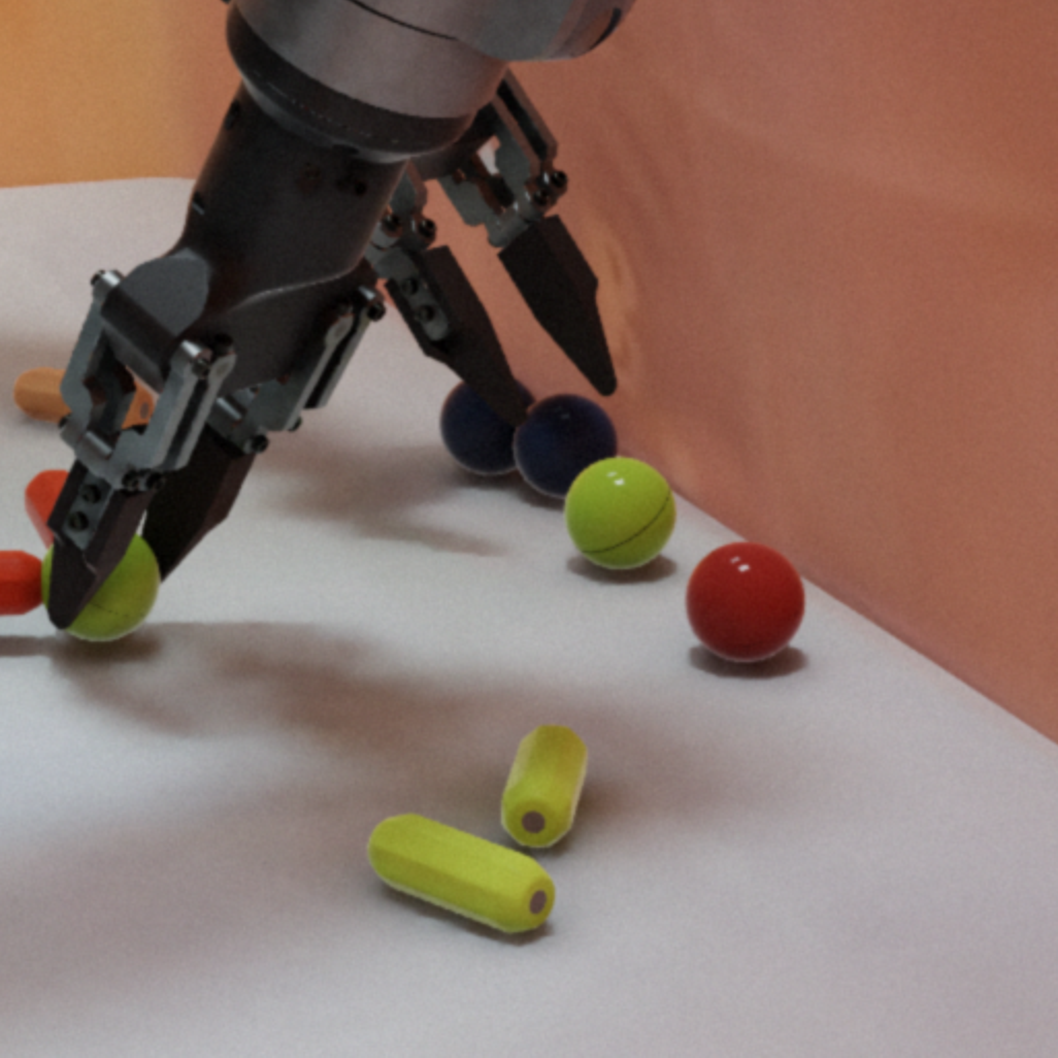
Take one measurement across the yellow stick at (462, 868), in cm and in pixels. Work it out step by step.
Real size: about 1.8 cm
Edges: (447, 909), (475, 837)
Size in the image = sqrt((475 - 447)^2 + (909 - 837)^2) = 77 px
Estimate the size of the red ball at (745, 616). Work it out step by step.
Real size: about 3.4 cm
Edges: (745, 542), (745, 661)
Size in the image = 661 - 542 = 119 px
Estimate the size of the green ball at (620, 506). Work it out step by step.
Real size: about 3.4 cm
Edges: (620, 458), (620, 569)
Size in the image = 569 - 458 = 111 px
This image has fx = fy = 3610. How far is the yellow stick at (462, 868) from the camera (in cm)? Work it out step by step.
Depth = focal length * real size / size in the image = 3610 * 1.8 / 77 = 84.4 cm
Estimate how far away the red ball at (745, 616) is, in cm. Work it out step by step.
Depth = focal length * real size / size in the image = 3610 * 3.4 / 119 = 103.1 cm
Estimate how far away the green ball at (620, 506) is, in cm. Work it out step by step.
Depth = focal length * real size / size in the image = 3610 * 3.4 / 111 = 110.6 cm
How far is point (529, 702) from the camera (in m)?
1.01
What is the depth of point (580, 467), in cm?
116.7
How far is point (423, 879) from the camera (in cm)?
86.7
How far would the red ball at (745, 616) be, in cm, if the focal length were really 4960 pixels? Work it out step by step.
Depth = focal length * real size / size in the image = 4960 * 3.4 / 119 = 141.7 cm
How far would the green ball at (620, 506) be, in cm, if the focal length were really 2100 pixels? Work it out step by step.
Depth = focal length * real size / size in the image = 2100 * 3.4 / 111 = 64.3 cm
